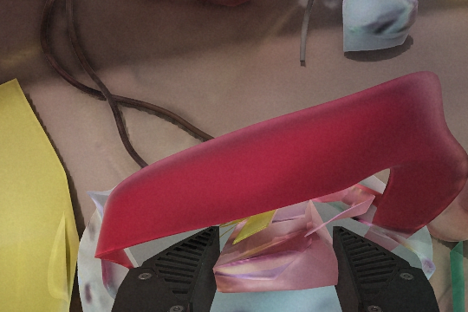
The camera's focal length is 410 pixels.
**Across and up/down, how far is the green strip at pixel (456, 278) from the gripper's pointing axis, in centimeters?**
right 17.1 and down 10.8

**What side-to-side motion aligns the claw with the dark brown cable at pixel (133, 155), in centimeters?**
left 12.6

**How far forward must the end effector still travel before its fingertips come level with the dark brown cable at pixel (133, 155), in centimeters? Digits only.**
15.7

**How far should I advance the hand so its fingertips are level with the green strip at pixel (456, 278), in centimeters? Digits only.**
16.1

